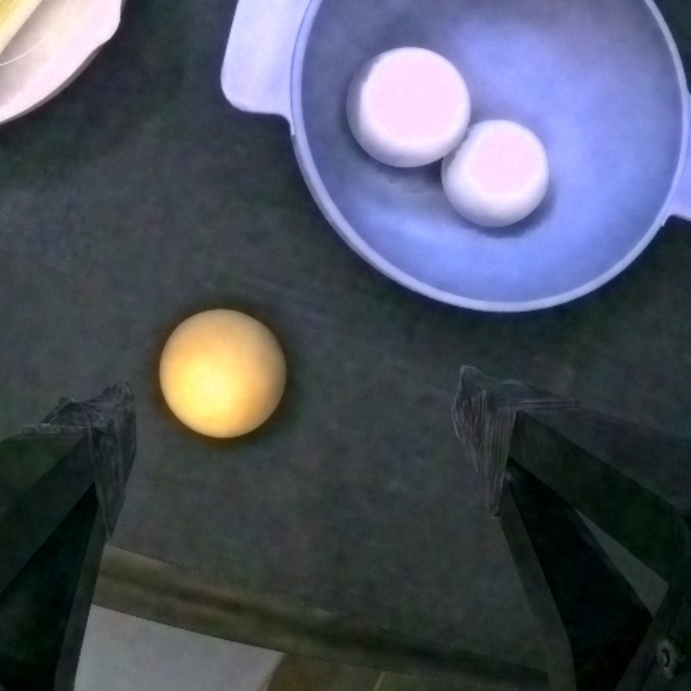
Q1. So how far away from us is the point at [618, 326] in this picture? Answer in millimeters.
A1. Its depth is about 269 mm.

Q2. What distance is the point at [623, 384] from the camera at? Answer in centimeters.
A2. About 27.4 cm from the camera.

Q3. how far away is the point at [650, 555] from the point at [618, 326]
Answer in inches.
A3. Roughly 7.8 in.

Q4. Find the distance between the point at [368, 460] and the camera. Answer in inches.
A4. It's roughly 10.4 in from the lens.

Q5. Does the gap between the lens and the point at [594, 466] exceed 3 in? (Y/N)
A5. Y

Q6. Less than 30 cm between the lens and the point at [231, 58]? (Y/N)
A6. Y

